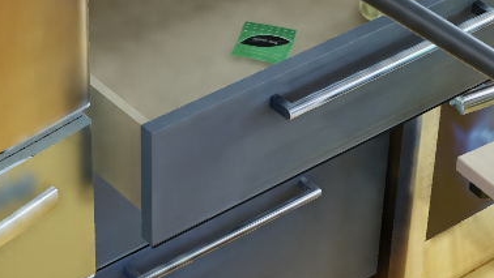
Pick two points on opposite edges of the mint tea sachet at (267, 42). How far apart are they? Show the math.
Actual span ≈ 6.8 cm
Edge pixels: (239, 37), (291, 48)
Span in pixels = √((291 − 239)² + (48 − 37)²) = 53 px
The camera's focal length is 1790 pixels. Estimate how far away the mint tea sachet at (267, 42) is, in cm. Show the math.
Distance from the camera = focal length × actual span / span in pixels = 1790 × 6.8 / 53 = 229.7 cm
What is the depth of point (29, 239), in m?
1.926
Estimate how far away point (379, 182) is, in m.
2.741
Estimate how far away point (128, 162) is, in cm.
199.9
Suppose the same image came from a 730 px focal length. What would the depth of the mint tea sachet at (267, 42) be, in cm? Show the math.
Distance from the camera = focal length × actual span / span in pixels = 730 × 6.8 / 53 = 93.7 cm
